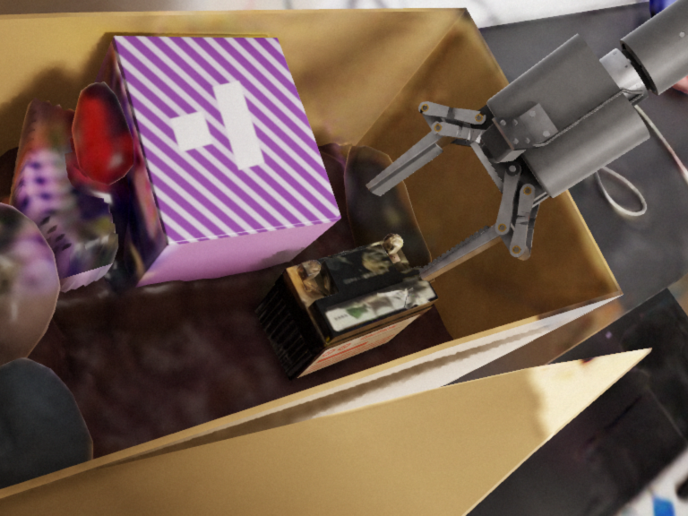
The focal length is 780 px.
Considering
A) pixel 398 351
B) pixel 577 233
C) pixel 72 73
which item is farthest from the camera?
pixel 398 351

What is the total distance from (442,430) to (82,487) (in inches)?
8.69

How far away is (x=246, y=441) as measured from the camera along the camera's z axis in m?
0.429

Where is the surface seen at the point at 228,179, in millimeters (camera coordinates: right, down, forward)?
(-83, -56, 564)

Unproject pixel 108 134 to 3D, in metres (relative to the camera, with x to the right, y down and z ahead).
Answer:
(-0.160, -0.084, 0.536)

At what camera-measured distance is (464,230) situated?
0.763 metres

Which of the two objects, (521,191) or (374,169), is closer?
(521,191)

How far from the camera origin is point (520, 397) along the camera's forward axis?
0.538 m

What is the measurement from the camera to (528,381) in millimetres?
550

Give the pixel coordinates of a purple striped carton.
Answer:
(193,195)

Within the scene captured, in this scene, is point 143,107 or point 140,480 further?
point 143,107

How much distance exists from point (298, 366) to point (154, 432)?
0.123m

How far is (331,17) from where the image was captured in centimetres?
65.6

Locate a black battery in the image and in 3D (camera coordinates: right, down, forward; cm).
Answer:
(317,327), at (-2.0, 5.4, 60.3)

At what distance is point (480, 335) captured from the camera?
1.786ft

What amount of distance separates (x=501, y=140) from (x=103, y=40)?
11.70 inches

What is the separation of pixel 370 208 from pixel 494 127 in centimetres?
21.7

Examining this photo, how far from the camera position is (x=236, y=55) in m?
0.607

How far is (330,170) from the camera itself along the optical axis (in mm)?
805
